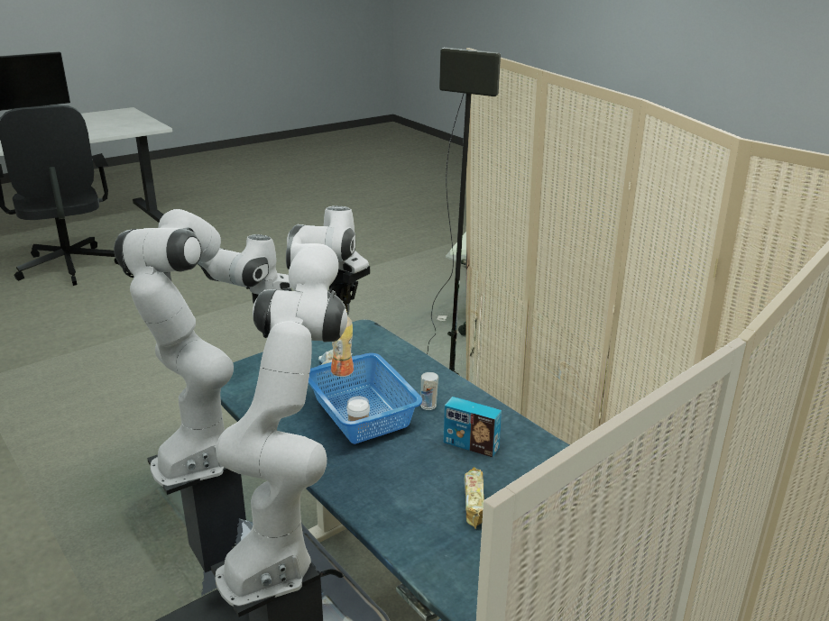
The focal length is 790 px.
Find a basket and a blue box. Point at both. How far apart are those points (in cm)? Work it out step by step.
Basket: pixel (403, 409), depth ≈ 235.4 cm
Blue box: pixel (479, 434), depth ≈ 231.8 cm
Difference in the image plane ≈ 23.6 cm
Depth difference = 235.4 − 231.8 = 3.6 cm
Total distance = √(difference in the image plane² + depth difference²) = √(23.6² + 3.6²) = 23.9 cm
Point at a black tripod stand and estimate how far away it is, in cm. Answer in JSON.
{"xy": [483, 74], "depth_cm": 280.7}
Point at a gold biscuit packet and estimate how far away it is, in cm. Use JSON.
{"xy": [474, 518], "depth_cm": 205.1}
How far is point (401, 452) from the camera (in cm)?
233.8
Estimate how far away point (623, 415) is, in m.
0.91
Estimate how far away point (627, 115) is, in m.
2.52
